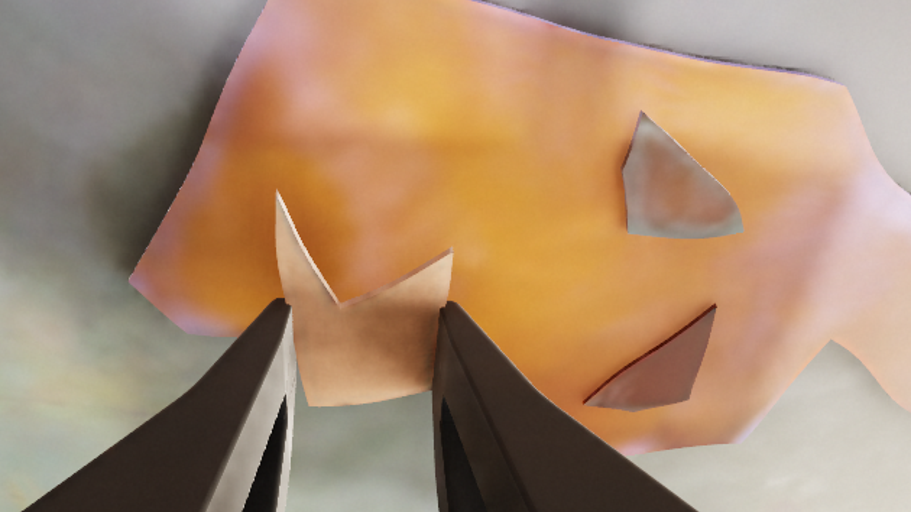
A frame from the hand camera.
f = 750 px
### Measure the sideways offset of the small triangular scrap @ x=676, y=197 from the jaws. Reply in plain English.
The left/right displacement of the small triangular scrap @ x=676, y=197 relative to the tool tip is 50 mm to the right.

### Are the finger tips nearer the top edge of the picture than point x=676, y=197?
No.

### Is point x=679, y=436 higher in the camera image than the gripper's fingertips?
No.

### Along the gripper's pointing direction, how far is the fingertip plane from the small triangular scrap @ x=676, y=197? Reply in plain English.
The fingertips would draw even with the small triangular scrap @ x=676, y=197 after a forward move of 14 mm.

